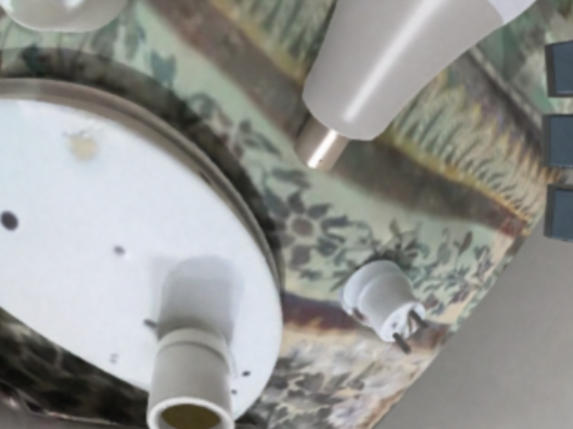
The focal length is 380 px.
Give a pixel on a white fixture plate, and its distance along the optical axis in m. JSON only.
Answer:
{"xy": [120, 290], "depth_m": 0.170}

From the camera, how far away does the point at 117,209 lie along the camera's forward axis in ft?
0.50

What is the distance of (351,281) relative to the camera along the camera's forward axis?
9.17 inches

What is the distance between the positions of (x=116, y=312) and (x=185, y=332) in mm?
37

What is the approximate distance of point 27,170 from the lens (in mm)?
132

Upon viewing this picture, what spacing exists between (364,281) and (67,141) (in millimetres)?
177

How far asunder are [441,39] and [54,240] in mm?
179

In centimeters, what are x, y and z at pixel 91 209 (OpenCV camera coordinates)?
(-8.4, 0.0, 14.8)

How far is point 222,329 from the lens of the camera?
0.20 m

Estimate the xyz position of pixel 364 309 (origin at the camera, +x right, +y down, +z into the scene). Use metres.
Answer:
(0.046, 0.058, 0.220)

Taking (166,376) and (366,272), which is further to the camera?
(366,272)

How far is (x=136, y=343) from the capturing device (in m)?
0.19

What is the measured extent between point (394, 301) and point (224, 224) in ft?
0.35

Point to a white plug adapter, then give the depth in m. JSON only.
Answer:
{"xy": [370, 287], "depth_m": 0.220}

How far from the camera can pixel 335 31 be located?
0.13 metres

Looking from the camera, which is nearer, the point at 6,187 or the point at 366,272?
the point at 6,187

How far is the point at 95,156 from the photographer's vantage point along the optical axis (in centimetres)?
13.8

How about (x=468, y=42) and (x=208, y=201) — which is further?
(x=208, y=201)

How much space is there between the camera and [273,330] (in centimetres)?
20.7
